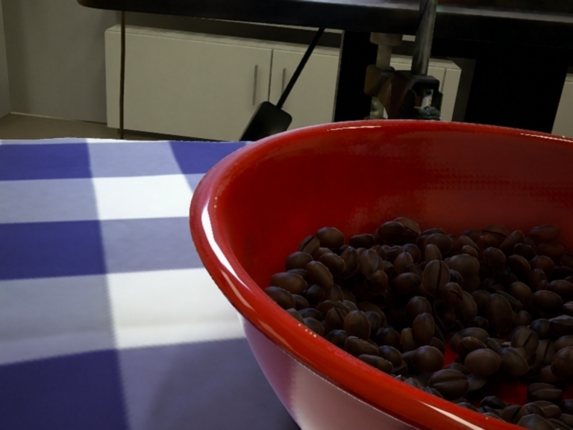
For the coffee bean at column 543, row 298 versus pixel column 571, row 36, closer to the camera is the coffee bean at column 543, row 298.
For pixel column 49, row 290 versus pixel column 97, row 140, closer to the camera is pixel column 49, row 290.
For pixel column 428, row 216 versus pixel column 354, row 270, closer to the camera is pixel column 354, row 270.
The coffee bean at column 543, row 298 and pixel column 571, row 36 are 10.6 inches apart.
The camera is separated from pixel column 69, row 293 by 8.3 inches.
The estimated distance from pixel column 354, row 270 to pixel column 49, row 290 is 3.8 inches.
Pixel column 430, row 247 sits 8.1 inches from the camera.
